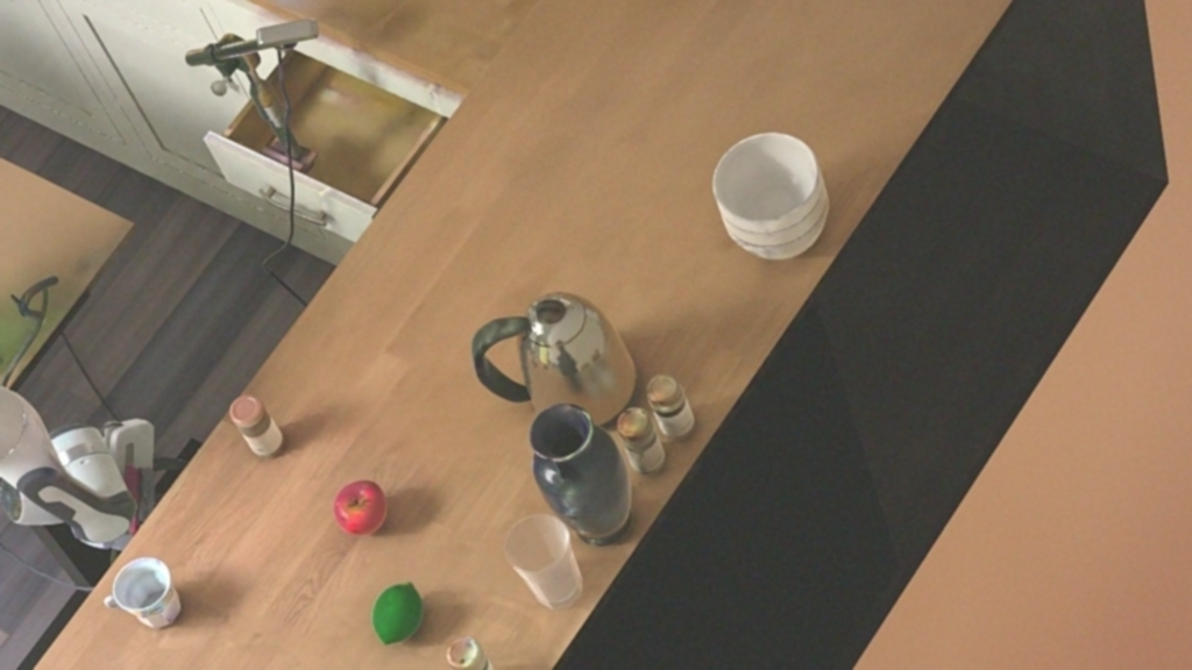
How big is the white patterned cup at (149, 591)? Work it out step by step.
True size ≈ 10.0 cm
Edges: (117, 575), (180, 607)
Size in pixels = √((180 − 117)² + (607 − 575)²) = 71 px
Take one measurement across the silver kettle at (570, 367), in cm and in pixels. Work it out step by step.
True size ≈ 19.6 cm
Edges: (493, 394), (626, 348)
Size in pixels = √((626 − 493)² + (394 − 348)²) = 141 px
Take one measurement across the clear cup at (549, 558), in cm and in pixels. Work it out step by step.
True size ≈ 8.1 cm
Edges: (523, 578), (570, 543)
Size in pixels = √((570 − 523)² + (578 − 543)²) = 59 px
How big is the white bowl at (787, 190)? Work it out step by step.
True size ≈ 15.2 cm
Edges: (715, 200), (818, 166)
Size in pixels = √((818 − 715)² + (200 − 166)²) = 108 px
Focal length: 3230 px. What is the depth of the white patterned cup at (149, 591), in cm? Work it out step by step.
Depth = focal length × true size / size in pixels = 3230 × 10.0 / 71 = 454.9 cm
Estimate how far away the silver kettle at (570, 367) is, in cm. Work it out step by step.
Depth = focal length × true size / size in pixels = 3230 × 19.6 / 141 = 449.0 cm
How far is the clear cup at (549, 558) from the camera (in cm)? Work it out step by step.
Depth = focal length × true size / size in pixels = 3230 × 8.1 / 59 = 443.4 cm
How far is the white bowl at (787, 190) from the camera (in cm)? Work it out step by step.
Depth = focal length × true size / size in pixels = 3230 × 15.2 / 108 = 454.6 cm
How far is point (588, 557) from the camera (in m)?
4.439
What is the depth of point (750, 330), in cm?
457.3
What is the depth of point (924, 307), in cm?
563.6
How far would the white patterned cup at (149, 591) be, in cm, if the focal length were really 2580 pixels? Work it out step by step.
Depth = focal length × true size / size in pixels = 2580 × 10.0 / 71 = 363.4 cm
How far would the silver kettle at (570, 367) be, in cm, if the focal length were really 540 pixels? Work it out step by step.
Depth = focal length × true size / size in pixels = 540 × 19.6 / 141 = 75.1 cm
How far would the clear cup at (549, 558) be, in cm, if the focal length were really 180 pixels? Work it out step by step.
Depth = focal length × true size / size in pixels = 180 × 8.1 / 59 = 24.7 cm
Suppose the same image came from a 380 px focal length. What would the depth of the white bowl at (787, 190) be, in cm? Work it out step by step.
Depth = focal length × true size / size in pixels = 380 × 15.2 / 108 = 53.5 cm
